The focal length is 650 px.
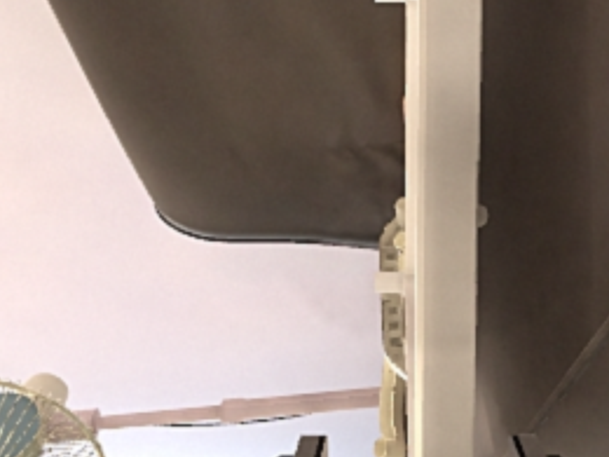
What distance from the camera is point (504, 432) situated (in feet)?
1.088

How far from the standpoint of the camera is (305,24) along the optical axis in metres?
0.740

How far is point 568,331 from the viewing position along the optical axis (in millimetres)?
202

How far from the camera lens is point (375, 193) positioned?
1014 millimetres

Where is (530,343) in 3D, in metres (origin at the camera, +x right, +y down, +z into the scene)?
(0.094, 0.046, 0.258)

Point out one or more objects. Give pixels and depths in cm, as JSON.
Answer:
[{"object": "cream plastic handle", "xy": [389, 392], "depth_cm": 92.4}, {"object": "standing fan", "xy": [19, 432], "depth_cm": 134.8}]

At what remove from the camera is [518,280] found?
27.2cm

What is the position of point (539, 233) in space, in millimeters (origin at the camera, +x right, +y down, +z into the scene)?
(89, 1, 230)

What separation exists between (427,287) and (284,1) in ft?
1.980

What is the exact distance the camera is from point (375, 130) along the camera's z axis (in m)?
0.888

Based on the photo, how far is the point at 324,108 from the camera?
854 mm

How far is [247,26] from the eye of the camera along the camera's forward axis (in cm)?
75.9

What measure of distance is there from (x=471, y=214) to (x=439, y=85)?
3.7 cm
